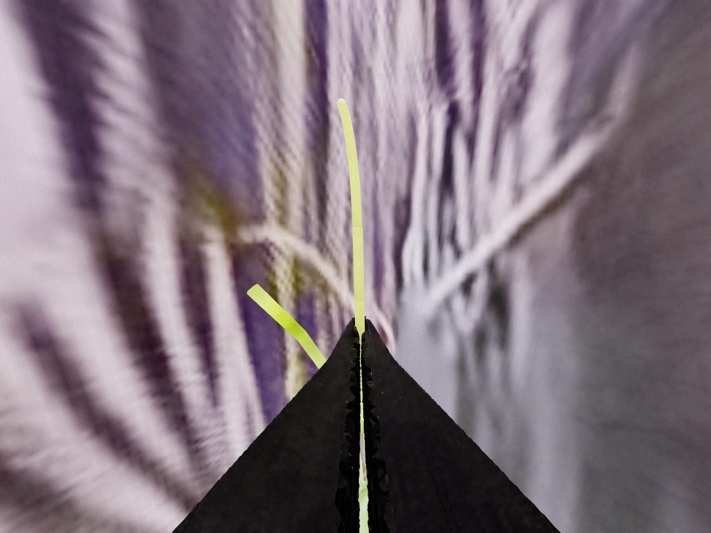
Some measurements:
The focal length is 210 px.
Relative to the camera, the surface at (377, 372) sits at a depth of 55 mm.
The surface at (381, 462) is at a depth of 34 mm.
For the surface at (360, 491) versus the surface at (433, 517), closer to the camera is the surface at (433, 517).
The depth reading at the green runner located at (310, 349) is 132 mm.
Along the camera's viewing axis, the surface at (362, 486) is 89 mm out.
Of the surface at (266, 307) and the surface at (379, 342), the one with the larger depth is the surface at (266, 307).
